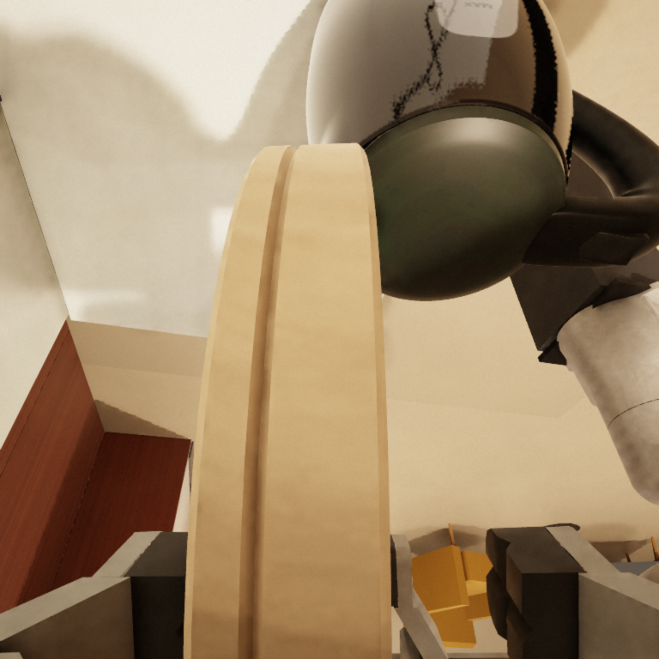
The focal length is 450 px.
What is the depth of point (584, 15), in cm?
98.8
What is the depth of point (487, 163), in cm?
18.4
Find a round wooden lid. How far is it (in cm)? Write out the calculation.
Location: (301, 460)
Opposite edges: (199, 401), (385, 401)
Size in the image = 385 - 199 = 186 px
Physical size ≈ 1.8 cm
Distance from the camera = focal length · physical size / size in the image = 450 · 1.8 / 186 = 4.4 cm
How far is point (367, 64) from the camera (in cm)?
20.6
